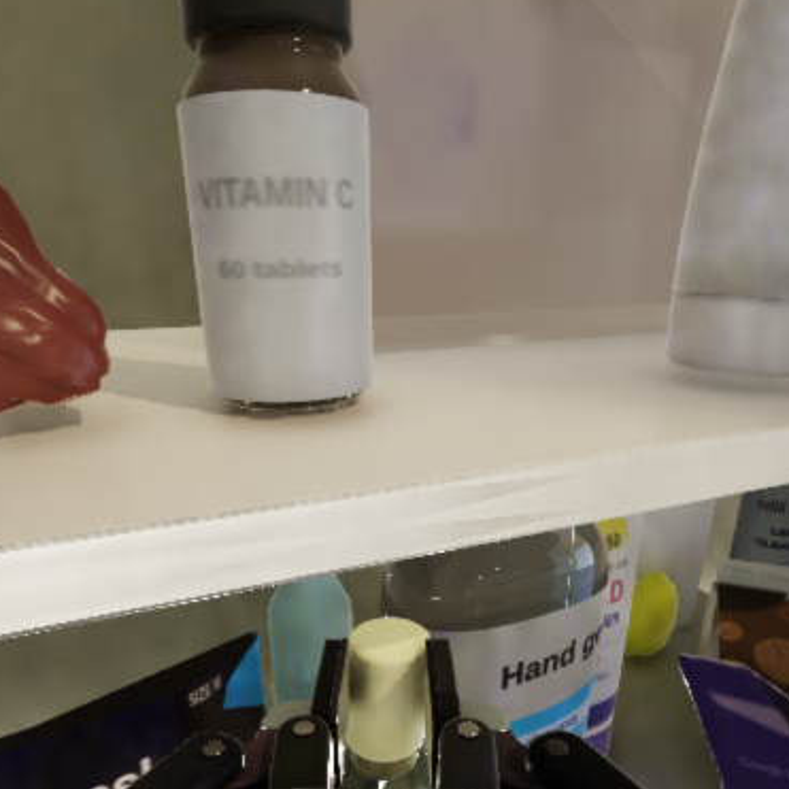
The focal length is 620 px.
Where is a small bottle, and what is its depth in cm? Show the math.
Pixel: (279, 186)
Edges: (189, 222), (369, 213)
Size in pixels = sqrt((369 - 189)^2 + (222 - 213)^2) = 180 px
Actual size: about 4.3 cm
Depth = focal length * actual size / size in pixels = 620 * 4.3 / 180 = 14.8 cm
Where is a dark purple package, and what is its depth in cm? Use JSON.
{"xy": [768, 775], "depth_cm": 31.8}
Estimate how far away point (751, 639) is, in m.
0.396
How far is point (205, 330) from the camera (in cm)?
15.9
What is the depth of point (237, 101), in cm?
13.1
